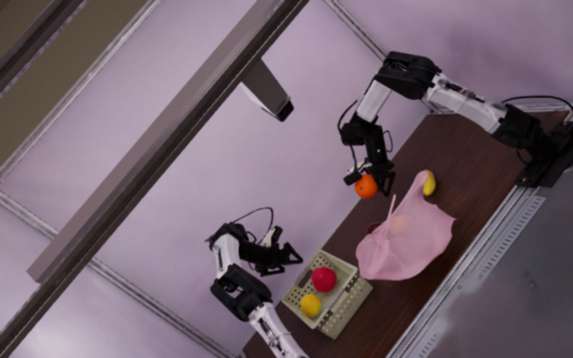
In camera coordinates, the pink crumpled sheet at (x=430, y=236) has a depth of 1.40 m.
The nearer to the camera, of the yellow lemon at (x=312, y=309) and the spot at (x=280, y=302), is the yellow lemon at (x=312, y=309).
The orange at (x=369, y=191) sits 1.65 m from the camera.
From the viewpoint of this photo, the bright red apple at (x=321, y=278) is 1.74 m away.
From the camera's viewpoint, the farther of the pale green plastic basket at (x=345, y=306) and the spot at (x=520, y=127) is the pale green plastic basket at (x=345, y=306).
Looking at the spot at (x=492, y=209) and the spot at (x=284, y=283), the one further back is the spot at (x=284, y=283).
